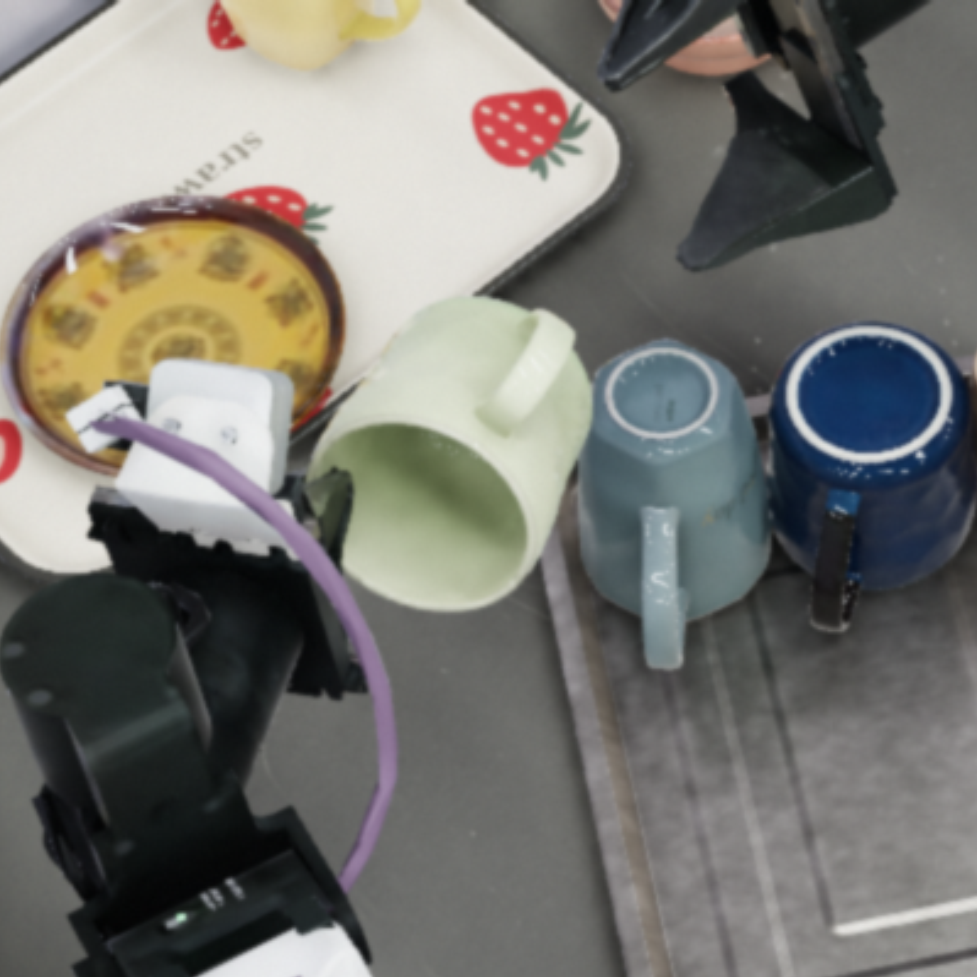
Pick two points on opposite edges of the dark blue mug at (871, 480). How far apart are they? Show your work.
Actual size ≈ 11.6 cm
Opposite edges: (855, 323), (883, 589)
Size in the image = sqrt((883 - 855)^2 + (589 - 323)^2) = 267 px
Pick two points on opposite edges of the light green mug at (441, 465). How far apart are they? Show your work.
Actual size ≈ 11.8 cm
Opposite edges: (390, 599), (505, 301)
Size in the image = sqrt((505 - 390)^2 + (599 - 301)^2) = 319 px
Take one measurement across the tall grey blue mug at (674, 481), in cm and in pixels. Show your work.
Actual size ≈ 13.7 cm
Opposite edges: (674, 340), (674, 668)
Size in the image = 668 - 340 = 328 px
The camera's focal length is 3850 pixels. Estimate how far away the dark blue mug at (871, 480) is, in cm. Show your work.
Depth = focal length * actual size / size in the image = 3850 * 11.6 / 267 = 167.3 cm
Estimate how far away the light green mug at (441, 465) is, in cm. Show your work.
Depth = focal length * actual size / size in the image = 3850 * 11.8 / 319 = 142.4 cm
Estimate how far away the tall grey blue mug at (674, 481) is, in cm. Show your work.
Depth = focal length * actual size / size in the image = 3850 * 13.7 / 328 = 160.8 cm
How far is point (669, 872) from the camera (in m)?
1.595
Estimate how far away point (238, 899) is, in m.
1.221
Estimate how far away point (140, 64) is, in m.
1.827
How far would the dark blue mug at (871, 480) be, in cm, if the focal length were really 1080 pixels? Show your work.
Depth = focal length * actual size / size in the image = 1080 * 11.6 / 267 = 46.9 cm
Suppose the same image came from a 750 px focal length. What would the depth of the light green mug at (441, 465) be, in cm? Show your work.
Depth = focal length * actual size / size in the image = 750 * 11.8 / 319 = 27.7 cm
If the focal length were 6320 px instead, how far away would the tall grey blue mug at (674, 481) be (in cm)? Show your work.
Depth = focal length * actual size / size in the image = 6320 * 13.7 / 328 = 264.0 cm
